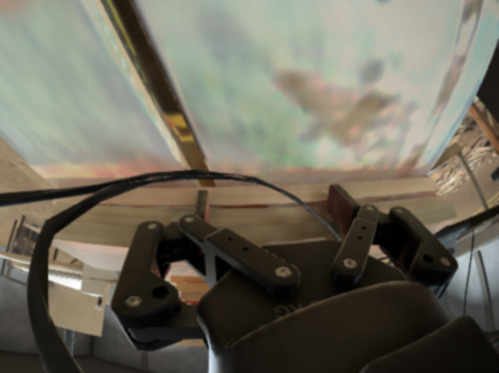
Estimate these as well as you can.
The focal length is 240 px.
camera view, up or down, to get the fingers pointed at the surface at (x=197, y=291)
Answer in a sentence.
Pointing the TCP at the surface at (x=197, y=291) means moving it in the image down.
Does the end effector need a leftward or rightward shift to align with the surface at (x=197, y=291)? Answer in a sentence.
For alignment with the surface at (x=197, y=291), the direction of travel is left.
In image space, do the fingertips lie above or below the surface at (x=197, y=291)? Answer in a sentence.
In the image, the fingertips are above the surface at (x=197, y=291).
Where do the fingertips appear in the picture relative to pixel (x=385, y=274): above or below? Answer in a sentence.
In the picture, the fingertips are above pixel (x=385, y=274).
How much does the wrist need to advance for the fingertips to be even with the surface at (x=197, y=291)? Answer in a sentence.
In the gripper's forward direction, the gap from the tips to the surface at (x=197, y=291) measures 119 mm.
